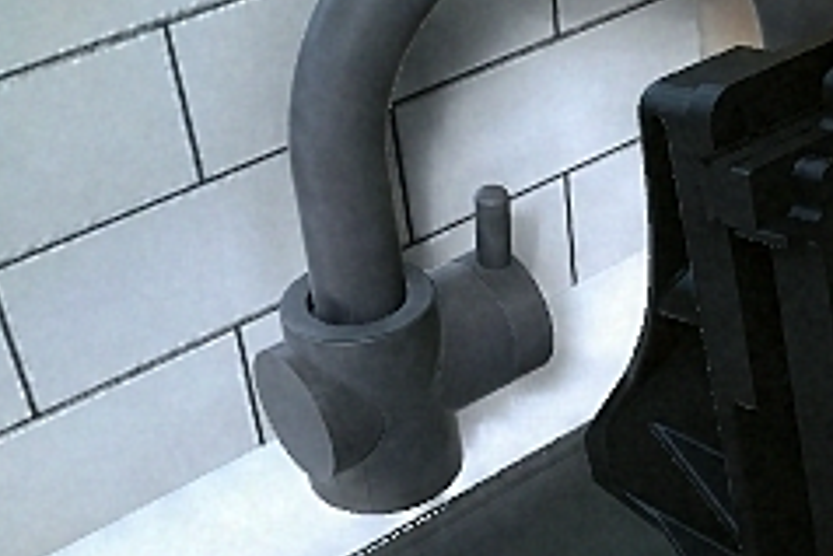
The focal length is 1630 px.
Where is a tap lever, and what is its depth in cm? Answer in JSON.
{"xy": [491, 239], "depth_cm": 36.8}
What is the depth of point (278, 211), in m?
0.367
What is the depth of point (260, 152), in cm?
35.7
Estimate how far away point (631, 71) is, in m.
0.420
